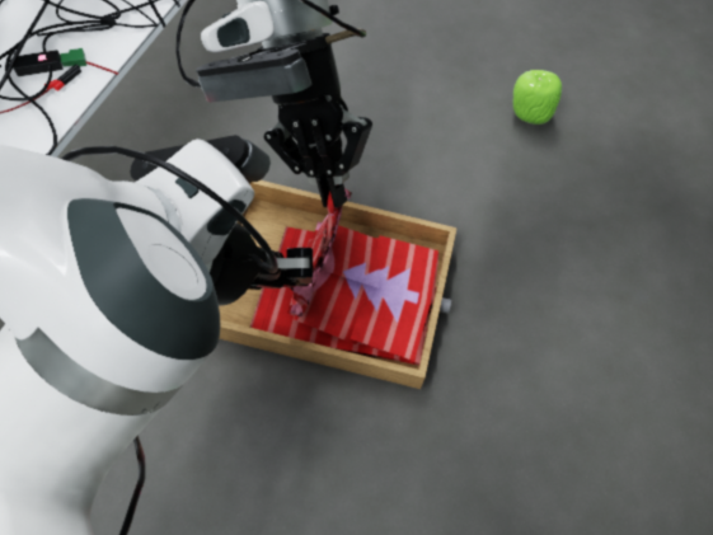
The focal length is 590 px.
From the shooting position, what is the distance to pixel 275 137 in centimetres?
67.1

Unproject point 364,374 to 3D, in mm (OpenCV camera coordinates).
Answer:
(10, 126, 694)

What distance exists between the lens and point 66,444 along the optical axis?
32.1 centimetres

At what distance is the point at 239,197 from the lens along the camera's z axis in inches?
16.85

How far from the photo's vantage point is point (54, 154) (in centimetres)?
85.0

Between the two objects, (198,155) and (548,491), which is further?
(548,491)

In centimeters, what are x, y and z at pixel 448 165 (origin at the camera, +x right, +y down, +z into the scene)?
(13.7, -15.1, 86.5)

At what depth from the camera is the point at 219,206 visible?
421 millimetres

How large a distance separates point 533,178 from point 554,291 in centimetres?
19.1

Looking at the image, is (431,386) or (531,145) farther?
(531,145)

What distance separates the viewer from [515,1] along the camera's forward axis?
3.510ft

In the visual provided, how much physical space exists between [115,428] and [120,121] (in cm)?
66.3

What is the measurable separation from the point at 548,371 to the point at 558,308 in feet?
0.301

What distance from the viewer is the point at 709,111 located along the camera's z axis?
0.949 metres

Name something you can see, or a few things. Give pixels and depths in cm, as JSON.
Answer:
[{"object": "box", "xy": [432, 234], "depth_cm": 77.4}, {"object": "green apple", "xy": [534, 107], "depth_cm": 86.9}]

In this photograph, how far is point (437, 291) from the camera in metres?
0.712

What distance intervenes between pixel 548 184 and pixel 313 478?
0.528 m

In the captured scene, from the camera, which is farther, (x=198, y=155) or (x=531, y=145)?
(x=531, y=145)
